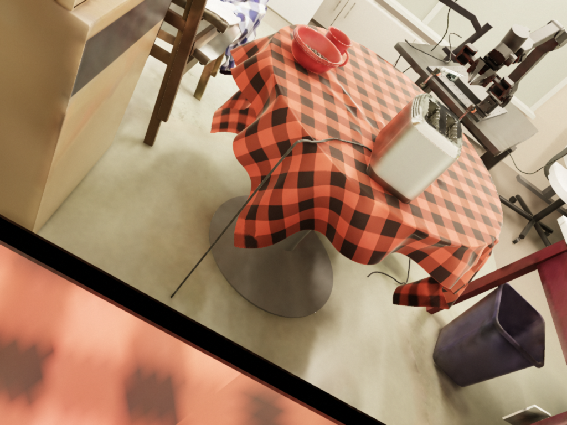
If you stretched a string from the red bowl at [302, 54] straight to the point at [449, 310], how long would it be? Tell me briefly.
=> distance from the red bowl at [302, 54] to the point at [449, 310] is roughly 1.63 m
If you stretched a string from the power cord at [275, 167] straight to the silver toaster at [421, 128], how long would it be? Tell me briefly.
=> distance from the power cord at [275, 167] to the silver toaster at [421, 128] is roughly 0.35 m
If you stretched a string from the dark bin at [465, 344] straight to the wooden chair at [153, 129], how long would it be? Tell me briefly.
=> distance from the dark bin at [465, 344] to the wooden chair at [153, 129] is roughly 1.53 m
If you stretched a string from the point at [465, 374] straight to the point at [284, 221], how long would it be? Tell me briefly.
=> distance from the point at [465, 374] to the point at [284, 221] is roughly 1.28 m
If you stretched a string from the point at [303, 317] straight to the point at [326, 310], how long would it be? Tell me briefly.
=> distance from the point at [303, 317] to the point at [326, 310] is roughly 0.13 m
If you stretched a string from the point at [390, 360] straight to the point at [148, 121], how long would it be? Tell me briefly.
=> distance from the point at [390, 360] to the point at [148, 121] is roughly 1.42 m
